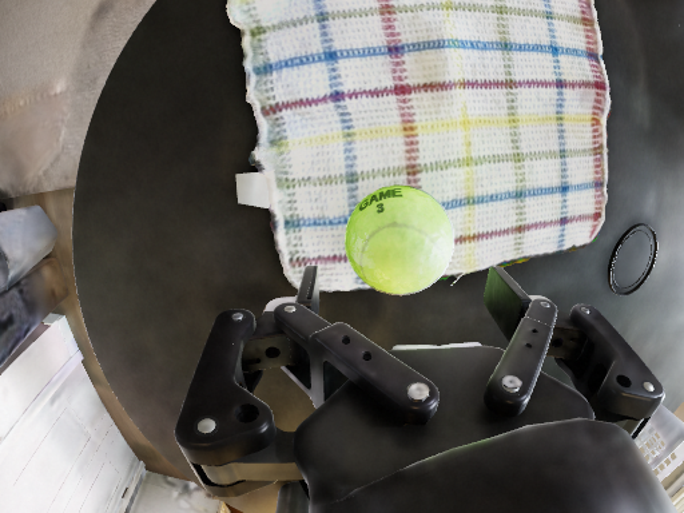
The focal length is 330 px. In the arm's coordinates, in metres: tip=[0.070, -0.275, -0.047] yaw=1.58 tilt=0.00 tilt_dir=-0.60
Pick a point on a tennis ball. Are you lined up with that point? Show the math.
Tennis ball: pixel (393, 250)
Going straight down, the gripper lands at: (399, 271)
Error right in the image ≈ -0.004 m
Error up in the image ≈ 0.012 m
Image right, in the arm's axes = (cos(yaw), sin(yaw)) = (cos(1.58), sin(1.58)) = (-0.009, 1.000)
Image up, in the arm's axes = (-sin(yaw), cos(yaw)) = (-1.000, -0.009)
Move = error right × image right + error up × image up = -0.004 × (-0.009, 1.000) + 0.012 × (-1.000, -0.009) = (-0.012, -0.004) m
Goal = tip + move = (0.070, -0.275) + (-0.012, -0.004) = (0.058, -0.279) m
Distance to move = √((-0.012)² + (-0.004)²) = 0.013 m
Lined up (within 0.02 m)? 0.013 < 0.02, so yes
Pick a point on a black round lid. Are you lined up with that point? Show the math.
Black round lid: pixel (623, 270)
Going straight down, the gripper lands at: (399, 271)
Error right in the image ≈ 0.261 m
Error up in the image ≈ -0.035 m
Image right, in the arm's axes = (cos(yaw), sin(yaw)) = (cos(1.58), sin(1.58)) = (-0.009, 1.000)
Image up, in the arm's axes = (-sin(yaw), cos(yaw)) = (-1.000, -0.009)
Move = error right × image right + error up × image up = 0.261 × (-0.009, 1.000) + (-0.035) × (-1.000, -0.009) = (0.033, 0.261) m
Goal = tip + move = (0.070, -0.275) + (0.033, 0.261) = (0.103, -0.014) m
Distance to move = √(0.033² + 0.261²) = 0.263 m
Lined up (within 0.02 m)? 0.263 ≥ 0.02, so no
